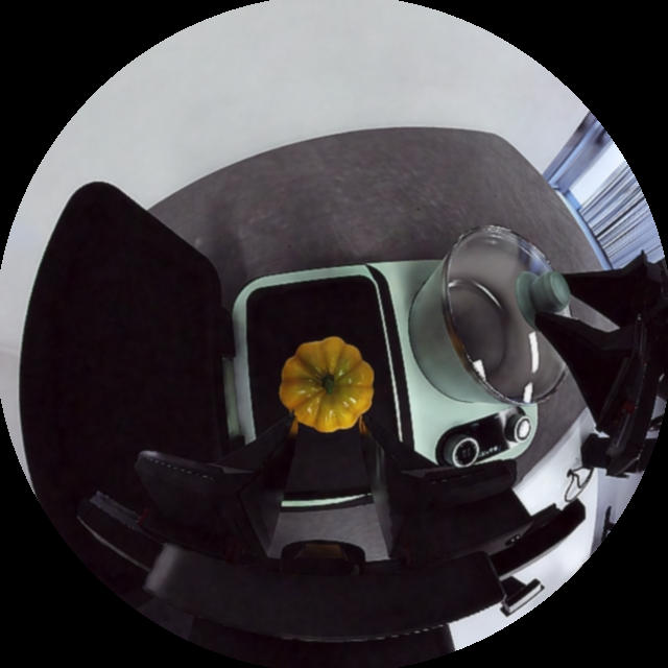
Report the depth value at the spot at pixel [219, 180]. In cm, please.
36 centimeters.
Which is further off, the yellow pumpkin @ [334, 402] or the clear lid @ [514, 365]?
The yellow pumpkin.
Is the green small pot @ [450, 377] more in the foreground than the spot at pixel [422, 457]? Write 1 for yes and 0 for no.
0
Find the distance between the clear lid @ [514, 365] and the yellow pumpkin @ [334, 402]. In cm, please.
14 centimeters.
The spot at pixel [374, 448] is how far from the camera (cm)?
9 centimeters.
